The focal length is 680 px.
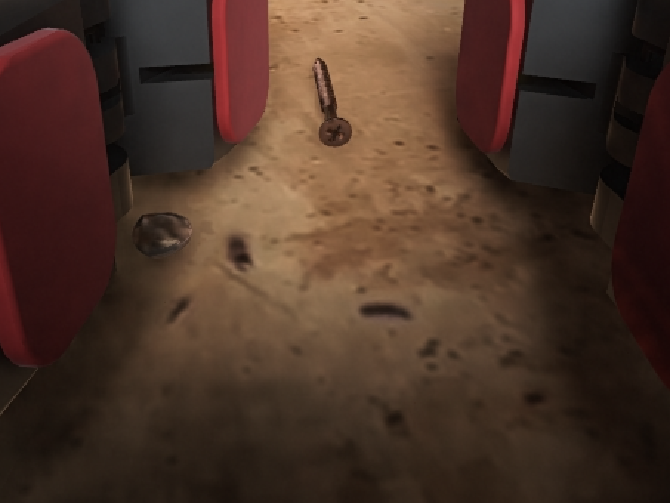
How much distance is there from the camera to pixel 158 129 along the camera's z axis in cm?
12.4

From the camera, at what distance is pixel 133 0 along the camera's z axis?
0.11 m

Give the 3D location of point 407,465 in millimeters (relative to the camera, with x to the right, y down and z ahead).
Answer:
(11, 32, 106)

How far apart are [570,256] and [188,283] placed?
7.6 cm

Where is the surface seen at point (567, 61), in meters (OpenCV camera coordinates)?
(0.040, -0.033, 0.116)

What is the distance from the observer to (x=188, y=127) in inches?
4.96

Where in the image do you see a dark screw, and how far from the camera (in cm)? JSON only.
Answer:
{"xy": [336, 133], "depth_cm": 16.2}

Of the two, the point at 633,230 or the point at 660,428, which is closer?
the point at 633,230

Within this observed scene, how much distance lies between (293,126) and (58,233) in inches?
4.03

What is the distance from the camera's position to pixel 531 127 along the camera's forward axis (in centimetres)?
12.4

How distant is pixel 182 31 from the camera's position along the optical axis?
0.385ft

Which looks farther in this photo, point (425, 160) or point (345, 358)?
point (425, 160)

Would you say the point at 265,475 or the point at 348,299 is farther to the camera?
the point at 348,299

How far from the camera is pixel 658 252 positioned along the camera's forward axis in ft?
0.25

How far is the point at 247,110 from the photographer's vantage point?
0.14 metres

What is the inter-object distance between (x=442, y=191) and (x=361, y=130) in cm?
2.9

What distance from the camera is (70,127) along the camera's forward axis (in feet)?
0.25

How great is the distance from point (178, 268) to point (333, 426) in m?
0.05
